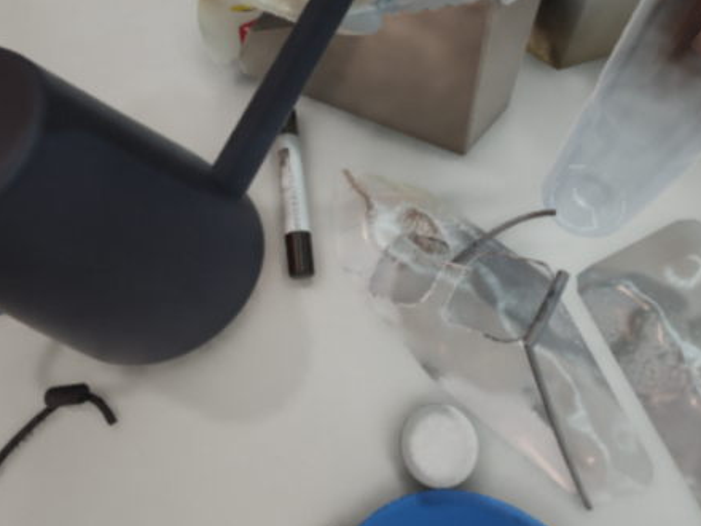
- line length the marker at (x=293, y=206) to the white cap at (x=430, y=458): 7.1 in
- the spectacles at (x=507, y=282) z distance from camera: 9.2 in
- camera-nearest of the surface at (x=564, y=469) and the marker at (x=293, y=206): The surface at (x=564, y=469)
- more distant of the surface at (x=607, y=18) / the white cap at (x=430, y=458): The surface at (x=607, y=18)
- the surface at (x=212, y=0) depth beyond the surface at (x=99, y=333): 2.4 in
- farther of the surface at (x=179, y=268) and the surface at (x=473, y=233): The surface at (x=473, y=233)
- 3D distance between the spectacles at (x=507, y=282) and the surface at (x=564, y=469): 4.7 in
